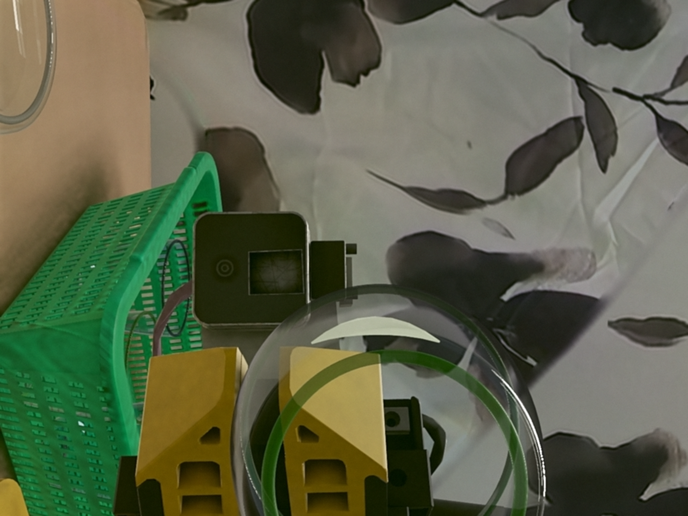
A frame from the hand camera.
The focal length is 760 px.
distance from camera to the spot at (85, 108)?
~61.4 centimeters
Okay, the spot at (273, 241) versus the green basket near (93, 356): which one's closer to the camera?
the spot at (273, 241)
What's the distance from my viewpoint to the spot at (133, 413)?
~43.3 centimeters
